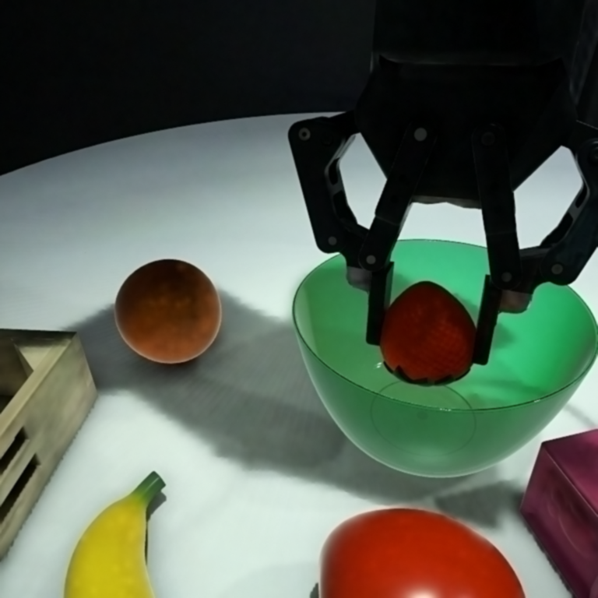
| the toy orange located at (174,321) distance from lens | 0.335m |
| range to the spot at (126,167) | 0.719m |
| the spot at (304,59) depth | 1.037m |
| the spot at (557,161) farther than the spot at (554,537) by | 0.437m |
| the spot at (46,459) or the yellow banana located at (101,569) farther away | The spot at (46,459) |
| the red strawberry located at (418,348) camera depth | 0.237m |
